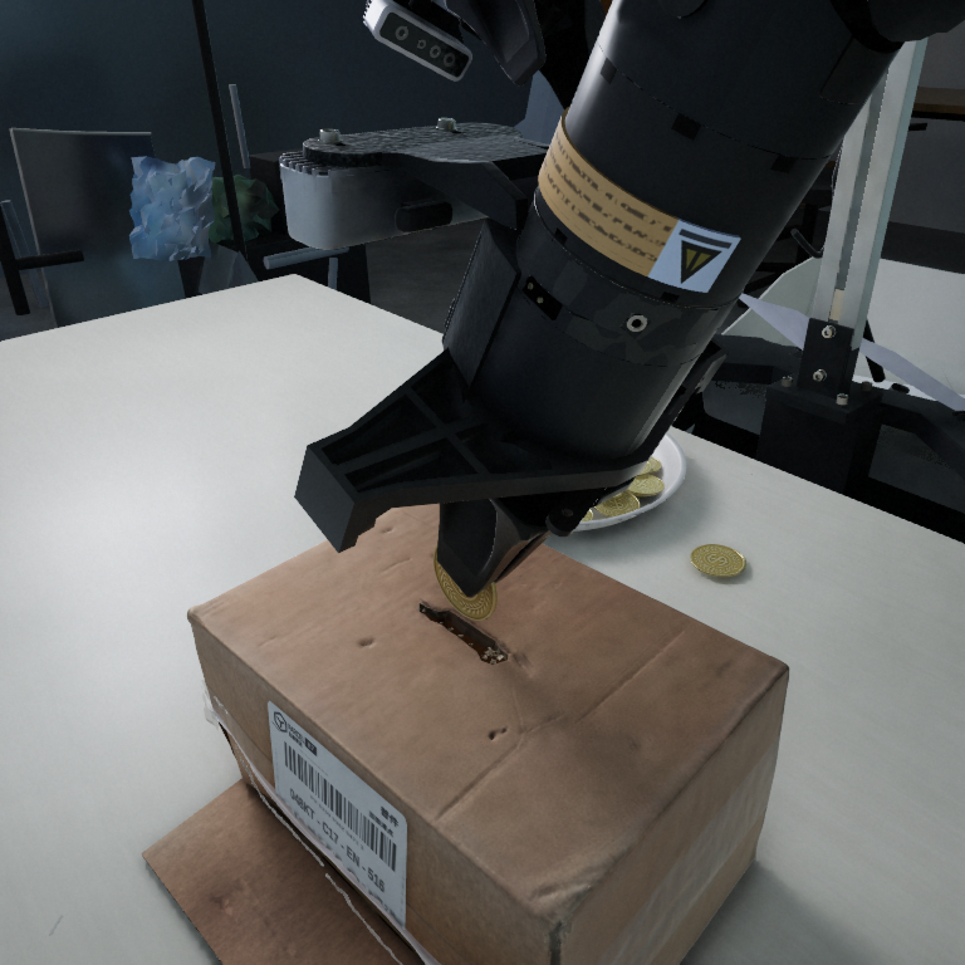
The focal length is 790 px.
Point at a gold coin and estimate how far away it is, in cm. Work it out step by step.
Location: (704, 558)
Endpoints: (691, 560), (745, 560)
Size in pixels = 745 - 691 = 54 px
True size ~ 3.5 cm
Depth = focal length * true size / size in pixels = 790 * 3.5 / 54 = 51.2 cm
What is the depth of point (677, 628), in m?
0.307
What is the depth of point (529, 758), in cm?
25.6
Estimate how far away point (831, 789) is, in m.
0.368
